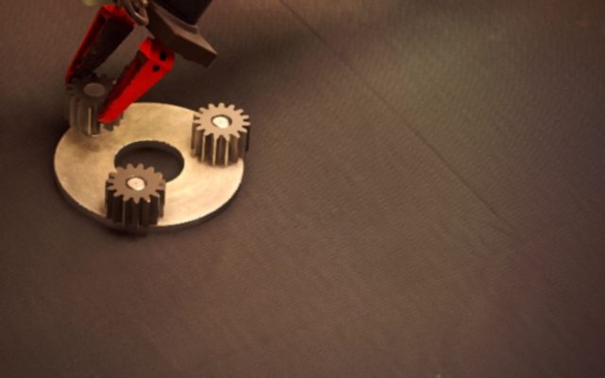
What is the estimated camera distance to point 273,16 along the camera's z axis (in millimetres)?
1802

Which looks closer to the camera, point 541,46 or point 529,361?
point 529,361

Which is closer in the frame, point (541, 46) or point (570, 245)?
point (570, 245)

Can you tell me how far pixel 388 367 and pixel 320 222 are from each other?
5.83 inches

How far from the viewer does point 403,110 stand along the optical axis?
5.661 feet

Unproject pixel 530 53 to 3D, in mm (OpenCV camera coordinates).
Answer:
(181, -107, 1792)

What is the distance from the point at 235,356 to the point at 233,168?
184 mm

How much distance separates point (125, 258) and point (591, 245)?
334 mm

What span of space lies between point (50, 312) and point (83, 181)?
0.418 feet

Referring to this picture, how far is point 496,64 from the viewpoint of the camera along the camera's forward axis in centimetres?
177.7

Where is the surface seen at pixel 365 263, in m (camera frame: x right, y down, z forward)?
(0.044, 0.052, 1.593)

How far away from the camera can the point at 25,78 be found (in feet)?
5.638

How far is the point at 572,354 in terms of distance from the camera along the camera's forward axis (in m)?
1.540

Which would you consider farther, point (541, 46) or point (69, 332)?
point (541, 46)

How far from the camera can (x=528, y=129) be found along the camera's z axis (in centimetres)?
171.9

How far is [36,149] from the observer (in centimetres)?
165.7

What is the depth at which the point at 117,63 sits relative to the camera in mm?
1741

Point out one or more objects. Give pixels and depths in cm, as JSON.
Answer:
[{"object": "metal gear", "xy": [203, 140], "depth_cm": 163.4}]
